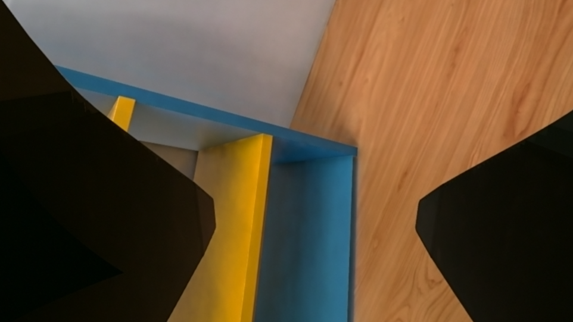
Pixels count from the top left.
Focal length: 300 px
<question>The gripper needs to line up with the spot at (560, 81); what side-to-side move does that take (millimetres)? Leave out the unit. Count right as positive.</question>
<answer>+204</answer>
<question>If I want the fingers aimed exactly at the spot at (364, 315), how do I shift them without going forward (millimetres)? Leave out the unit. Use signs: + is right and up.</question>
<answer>(+64, -245)</answer>
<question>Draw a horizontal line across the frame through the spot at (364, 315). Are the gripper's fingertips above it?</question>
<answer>yes</answer>
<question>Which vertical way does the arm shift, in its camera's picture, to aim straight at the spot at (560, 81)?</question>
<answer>up</answer>
